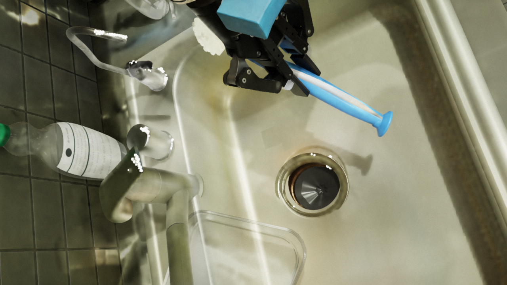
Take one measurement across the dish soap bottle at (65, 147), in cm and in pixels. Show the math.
Real size ≈ 7.5 cm
Edges: (57, 172), (73, 123)
Size in pixels = sqrt((73 - 57)^2 + (172 - 123)^2) = 52 px
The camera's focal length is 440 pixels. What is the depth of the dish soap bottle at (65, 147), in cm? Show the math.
Depth = focal length * real size / size in pixels = 440 * 7.5 / 52 = 63.5 cm
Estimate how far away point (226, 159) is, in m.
0.751
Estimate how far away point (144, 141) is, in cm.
61.7
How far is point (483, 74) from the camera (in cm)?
48.9
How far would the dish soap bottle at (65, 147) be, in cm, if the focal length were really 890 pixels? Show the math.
Depth = focal length * real size / size in pixels = 890 * 7.5 / 52 = 128.4 cm
